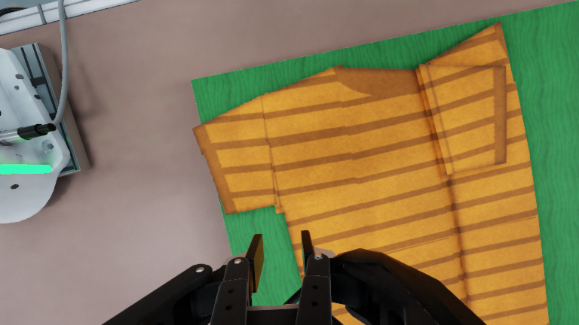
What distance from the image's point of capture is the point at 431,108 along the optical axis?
0.685ft

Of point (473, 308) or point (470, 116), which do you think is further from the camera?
point (473, 308)

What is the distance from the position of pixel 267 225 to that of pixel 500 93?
0.27 meters

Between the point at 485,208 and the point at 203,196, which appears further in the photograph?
the point at 203,196

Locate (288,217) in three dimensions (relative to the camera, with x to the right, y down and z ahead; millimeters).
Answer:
(-1, 58, 223)

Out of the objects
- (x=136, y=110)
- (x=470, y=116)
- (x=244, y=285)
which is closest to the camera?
(x=244, y=285)

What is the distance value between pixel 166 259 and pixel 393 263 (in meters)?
0.34

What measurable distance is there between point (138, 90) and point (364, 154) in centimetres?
30.6

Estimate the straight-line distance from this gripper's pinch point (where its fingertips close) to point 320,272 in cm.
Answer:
6.4

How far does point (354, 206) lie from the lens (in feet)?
0.73

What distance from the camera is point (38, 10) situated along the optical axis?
280 millimetres

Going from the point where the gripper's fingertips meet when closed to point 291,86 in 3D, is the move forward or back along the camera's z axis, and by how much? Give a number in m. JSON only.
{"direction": "forward", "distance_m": 0.051}

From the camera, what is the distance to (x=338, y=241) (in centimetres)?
22.6

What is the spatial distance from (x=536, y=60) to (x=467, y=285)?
246 mm

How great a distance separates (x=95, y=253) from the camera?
0.31 metres

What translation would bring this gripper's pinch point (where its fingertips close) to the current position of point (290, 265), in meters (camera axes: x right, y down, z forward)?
(0.007, 0.050, 0.071)

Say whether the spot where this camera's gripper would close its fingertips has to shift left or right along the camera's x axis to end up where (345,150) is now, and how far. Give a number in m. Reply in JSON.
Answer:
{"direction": "right", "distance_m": 0.063}

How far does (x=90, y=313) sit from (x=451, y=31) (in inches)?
23.26

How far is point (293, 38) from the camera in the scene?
0.934 ft

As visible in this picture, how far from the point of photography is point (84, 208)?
300mm

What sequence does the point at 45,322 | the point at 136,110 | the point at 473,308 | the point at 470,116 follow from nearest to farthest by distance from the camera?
1. the point at 470,116
2. the point at 473,308
3. the point at 136,110
4. the point at 45,322

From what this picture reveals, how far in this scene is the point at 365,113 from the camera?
215 mm

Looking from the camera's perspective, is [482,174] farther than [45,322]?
No

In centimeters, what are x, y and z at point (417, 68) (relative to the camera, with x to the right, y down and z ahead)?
(12.9, -9.6, 21.3)

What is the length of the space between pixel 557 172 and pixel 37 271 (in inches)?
26.64

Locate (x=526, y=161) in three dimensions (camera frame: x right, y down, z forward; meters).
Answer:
(0.244, -0.001, 0.217)

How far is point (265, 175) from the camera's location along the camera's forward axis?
21.9 cm
